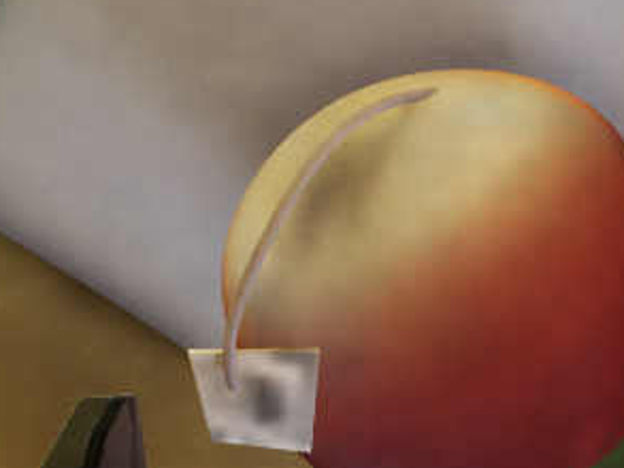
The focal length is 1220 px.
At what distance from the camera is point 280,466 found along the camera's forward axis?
26.8cm

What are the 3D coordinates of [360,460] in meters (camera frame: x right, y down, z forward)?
(0.008, 0.036, 0.191)

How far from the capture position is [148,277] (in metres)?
0.262

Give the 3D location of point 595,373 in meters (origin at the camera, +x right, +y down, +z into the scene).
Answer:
(0.044, 0.021, 0.183)

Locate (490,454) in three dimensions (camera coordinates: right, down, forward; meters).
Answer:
(0.028, 0.034, 0.185)

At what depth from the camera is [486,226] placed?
0.175 metres

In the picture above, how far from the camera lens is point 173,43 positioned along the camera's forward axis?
22.9 centimetres

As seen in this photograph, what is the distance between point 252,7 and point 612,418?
9.6 centimetres

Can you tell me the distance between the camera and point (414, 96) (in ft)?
0.591

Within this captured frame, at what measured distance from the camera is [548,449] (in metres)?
0.187

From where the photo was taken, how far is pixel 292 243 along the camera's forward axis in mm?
182

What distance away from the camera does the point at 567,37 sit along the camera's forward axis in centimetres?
21.5

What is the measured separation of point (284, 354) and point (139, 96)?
0.262 feet

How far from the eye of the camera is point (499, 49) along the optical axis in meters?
0.219

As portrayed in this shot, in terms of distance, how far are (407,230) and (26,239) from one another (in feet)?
0.371

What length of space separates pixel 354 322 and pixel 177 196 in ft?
0.262
